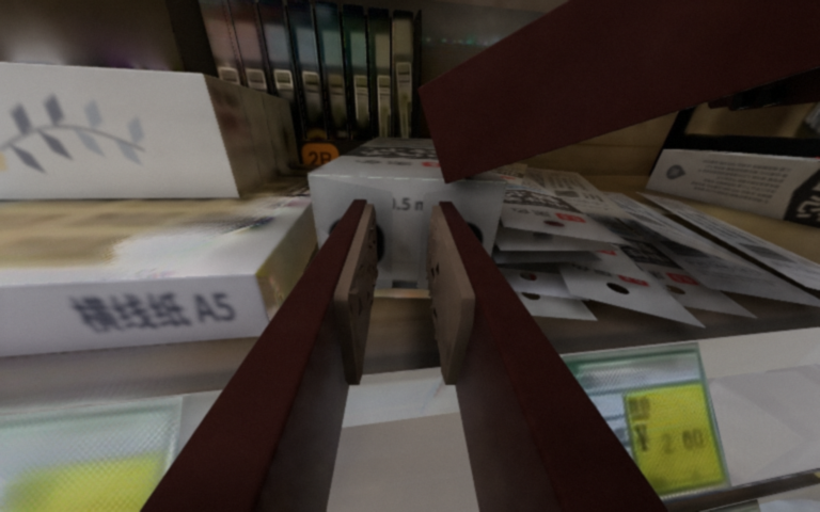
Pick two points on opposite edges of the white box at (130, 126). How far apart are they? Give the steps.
Physical span ≈ 5.4 cm
Edge pixels: (130, 69), (130, 198)
Span in pixels = 198 − 69 = 129 px
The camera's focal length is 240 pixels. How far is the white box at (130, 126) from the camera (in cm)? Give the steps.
Distance from the camera = focal length × physical span / span in pixels = 240 × 5.4 / 129 = 10.0 cm
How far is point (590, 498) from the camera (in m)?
0.017
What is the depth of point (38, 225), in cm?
8.4
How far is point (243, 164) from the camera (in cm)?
12.7
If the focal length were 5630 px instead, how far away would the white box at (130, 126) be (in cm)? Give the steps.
Distance from the camera = focal length × physical span / span in pixels = 5630 × 5.4 / 129 = 235.7 cm
